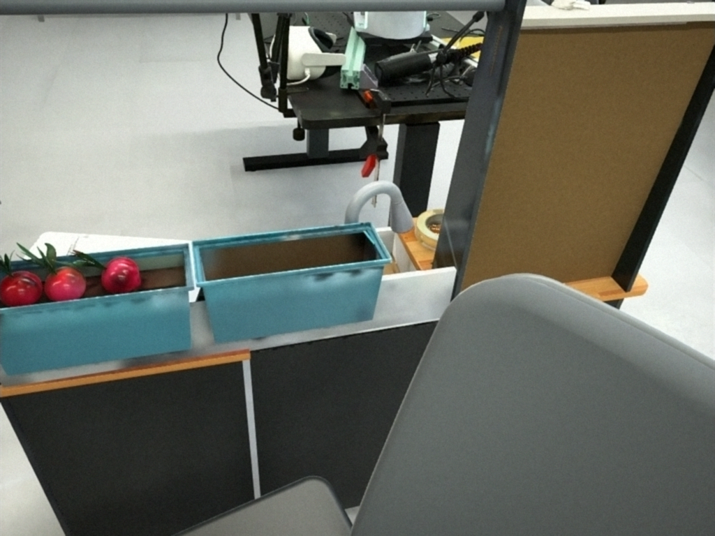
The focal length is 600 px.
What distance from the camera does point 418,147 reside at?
1385 mm

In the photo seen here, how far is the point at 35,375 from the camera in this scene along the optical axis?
0.821 meters

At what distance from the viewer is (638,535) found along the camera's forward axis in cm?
35.8

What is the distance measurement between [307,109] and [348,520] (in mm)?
866

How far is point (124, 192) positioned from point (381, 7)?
6.014 feet

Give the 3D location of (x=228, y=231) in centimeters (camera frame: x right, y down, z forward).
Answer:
(-45.4, -12.9, 211.1)

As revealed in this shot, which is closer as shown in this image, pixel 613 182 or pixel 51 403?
pixel 51 403

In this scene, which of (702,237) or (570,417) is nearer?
(570,417)

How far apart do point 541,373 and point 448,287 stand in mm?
563

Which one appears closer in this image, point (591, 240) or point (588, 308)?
point (588, 308)

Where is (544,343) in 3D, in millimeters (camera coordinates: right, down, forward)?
(117, 47, 374)

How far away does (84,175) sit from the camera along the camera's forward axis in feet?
7.681

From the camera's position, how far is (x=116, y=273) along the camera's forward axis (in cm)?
75.9

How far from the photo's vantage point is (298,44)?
4.153 ft

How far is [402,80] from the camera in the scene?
4.337 feet

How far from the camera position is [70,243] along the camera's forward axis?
39.55 inches

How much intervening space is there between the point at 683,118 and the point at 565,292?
2.165 feet
